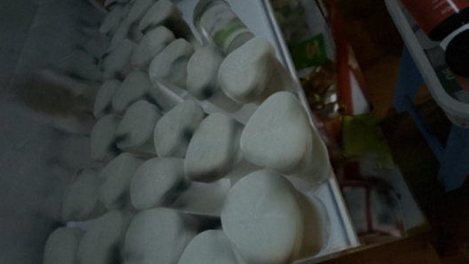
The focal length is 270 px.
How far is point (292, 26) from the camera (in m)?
0.993
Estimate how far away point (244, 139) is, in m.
0.190
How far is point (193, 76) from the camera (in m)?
0.245
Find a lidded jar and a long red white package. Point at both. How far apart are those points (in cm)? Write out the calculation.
Lidded jar: pixel (282, 120), depth ≈ 17.9 cm
Long red white package: pixel (362, 102), depth ≈ 74.1 cm
Offset in the image plane ≈ 25.1 cm
Depth offset = 74.1 - 17.9 = 56.2 cm
Distance = sqrt(offset in the image plane^2 + depth offset^2) = sqrt(25.1^2 + 56.2^2) = 61.6 cm
